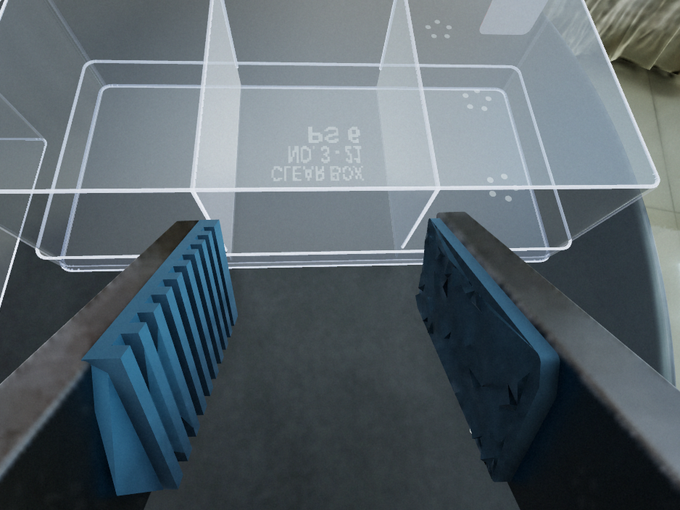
Per the end effector's camera, does it need to go up or down to point at the spot at pixel (631, 270)? Answer in a sentence.
Answer:
Per the wrist feed, pointing the jaws at the spot at pixel (631, 270) needs a move down.
I want to know the distance between the gripper fingertips and the spot at pixel (655, 314). Answer in a sentence.
Answer:
The separation between the fingertips and the spot at pixel (655, 314) measures 15.9 centimetres.
How far are the pincers' tips from the spot at pixel (259, 414)? Answer in a sentence.
Answer:
The separation between the fingertips and the spot at pixel (259, 414) measures 7.6 centimetres.
how much to nudge the hand left or right for the spot at pixel (631, 270)
Answer in a sentence.
Answer:
The arm's lateral step to align the jaws with the spot at pixel (631, 270) is 13.7 centimetres to the right.
Camera-to-spot at pixel (631, 270) range? Answer in a sentence.
Answer:
By my estimate, the spot at pixel (631, 270) is 15.2 centimetres from the camera.
